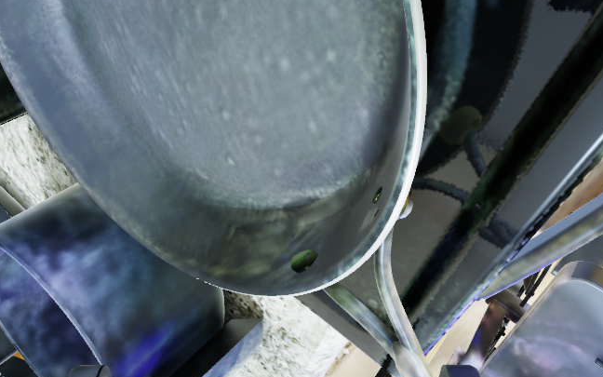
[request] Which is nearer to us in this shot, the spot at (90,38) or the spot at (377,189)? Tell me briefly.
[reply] The spot at (377,189).
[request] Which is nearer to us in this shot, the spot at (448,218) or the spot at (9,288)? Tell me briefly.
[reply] The spot at (448,218).
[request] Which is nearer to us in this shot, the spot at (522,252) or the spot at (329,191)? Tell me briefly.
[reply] The spot at (329,191).
